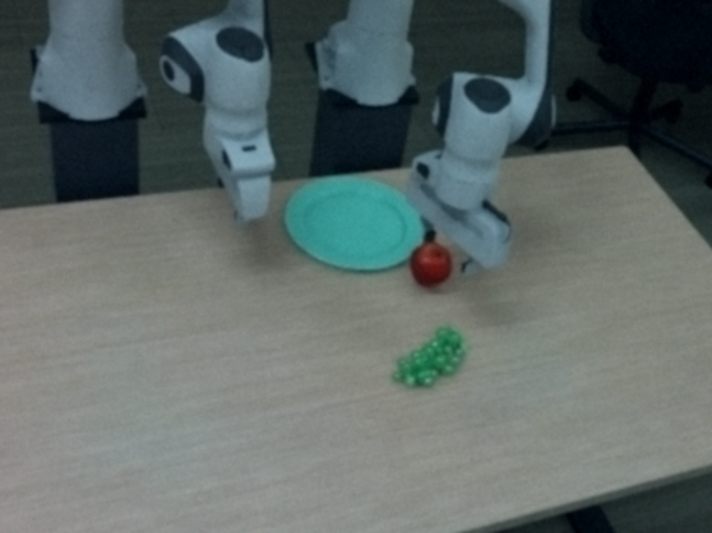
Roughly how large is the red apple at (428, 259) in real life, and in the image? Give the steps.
Actual size ~ 7.5 cm
Opposite edges: (421, 244), (441, 285)
Size in pixels = sqrt((441 - 421)**2 + (285 - 244)**2) = 46 px
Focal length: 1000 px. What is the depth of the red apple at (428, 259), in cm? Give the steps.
Distance = focal length * actual size / size in pixels = 1000 * 7.5 / 46 = 163.0 cm
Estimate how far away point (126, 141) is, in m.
1.710
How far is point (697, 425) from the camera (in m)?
1.553
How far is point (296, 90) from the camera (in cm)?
324.7
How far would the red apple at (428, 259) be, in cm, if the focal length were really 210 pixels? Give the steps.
Distance = focal length * actual size / size in pixels = 210 * 7.5 / 46 = 34.2 cm
